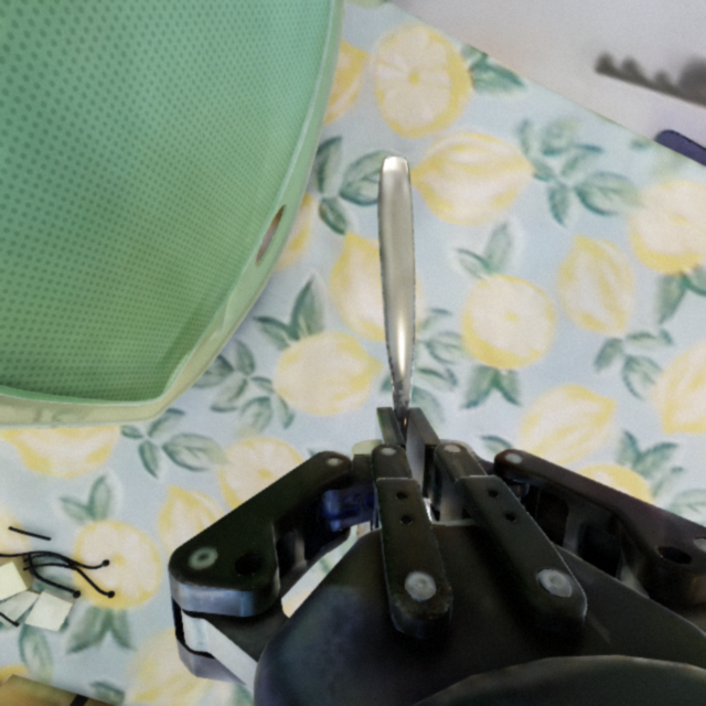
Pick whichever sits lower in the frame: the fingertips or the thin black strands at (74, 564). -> The thin black strands at (74, 564)
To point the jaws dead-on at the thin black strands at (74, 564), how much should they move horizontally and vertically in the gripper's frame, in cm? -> left by 24.1 / down by 16.9
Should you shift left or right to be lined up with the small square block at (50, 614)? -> left
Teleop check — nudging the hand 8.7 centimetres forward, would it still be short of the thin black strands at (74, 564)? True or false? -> True
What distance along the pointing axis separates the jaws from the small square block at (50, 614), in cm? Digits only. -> 10.2
